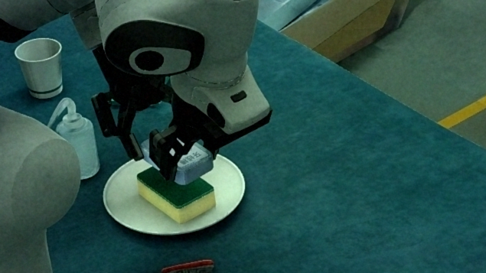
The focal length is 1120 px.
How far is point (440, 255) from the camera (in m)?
1.488
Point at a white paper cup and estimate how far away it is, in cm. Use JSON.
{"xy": [48, 57], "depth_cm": 184.2}
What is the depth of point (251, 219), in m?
1.561
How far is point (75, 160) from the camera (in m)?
1.072
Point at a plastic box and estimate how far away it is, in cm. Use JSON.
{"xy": [186, 180], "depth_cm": 148.7}
